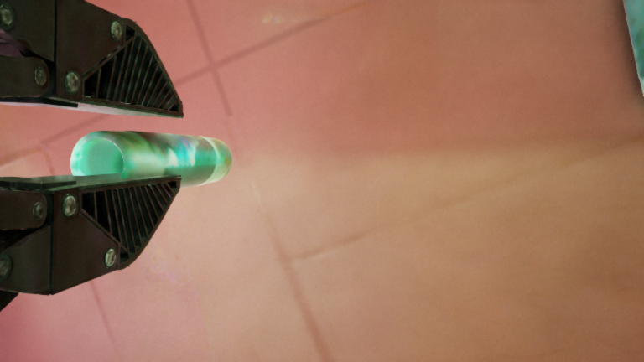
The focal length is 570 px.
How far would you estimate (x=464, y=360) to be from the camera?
301mm

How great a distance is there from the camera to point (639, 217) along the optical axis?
27.9 cm

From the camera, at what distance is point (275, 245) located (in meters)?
0.32

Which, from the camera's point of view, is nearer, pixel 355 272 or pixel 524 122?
pixel 524 122

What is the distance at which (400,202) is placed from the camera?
12.07 inches

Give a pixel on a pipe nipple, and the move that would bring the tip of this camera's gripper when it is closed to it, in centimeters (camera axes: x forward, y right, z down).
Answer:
(184, 157), offset (0.6, 1.1, -0.2)

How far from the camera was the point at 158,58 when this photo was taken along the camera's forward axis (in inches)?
6.82

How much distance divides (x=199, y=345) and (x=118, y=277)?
2.57 inches

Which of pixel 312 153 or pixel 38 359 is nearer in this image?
pixel 312 153

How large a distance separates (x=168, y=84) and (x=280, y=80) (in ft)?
0.47

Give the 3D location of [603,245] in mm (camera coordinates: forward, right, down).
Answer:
(284, 139, 32)

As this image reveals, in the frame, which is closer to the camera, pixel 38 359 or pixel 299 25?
pixel 299 25

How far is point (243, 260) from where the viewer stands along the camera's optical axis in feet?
1.08

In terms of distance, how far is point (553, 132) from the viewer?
0.943ft

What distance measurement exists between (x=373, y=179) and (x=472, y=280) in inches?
2.91

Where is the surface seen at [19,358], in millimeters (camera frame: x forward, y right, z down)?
(367, -194, 114)

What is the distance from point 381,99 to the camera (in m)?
0.31

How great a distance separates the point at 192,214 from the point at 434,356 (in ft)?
0.52
